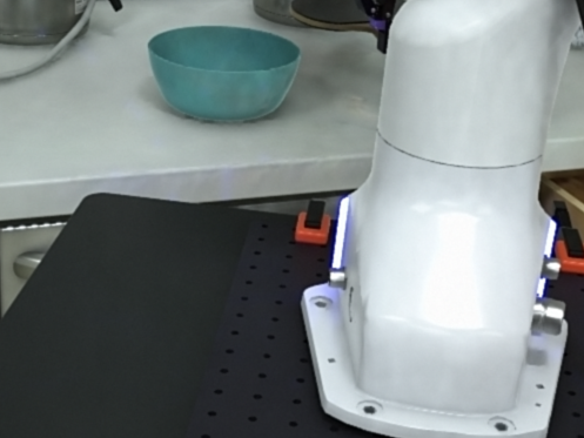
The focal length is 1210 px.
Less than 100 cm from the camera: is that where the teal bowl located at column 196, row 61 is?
nope
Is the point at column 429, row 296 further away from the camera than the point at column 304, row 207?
nope
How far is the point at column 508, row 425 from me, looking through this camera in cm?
74.2 cm
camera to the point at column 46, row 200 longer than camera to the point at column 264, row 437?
yep
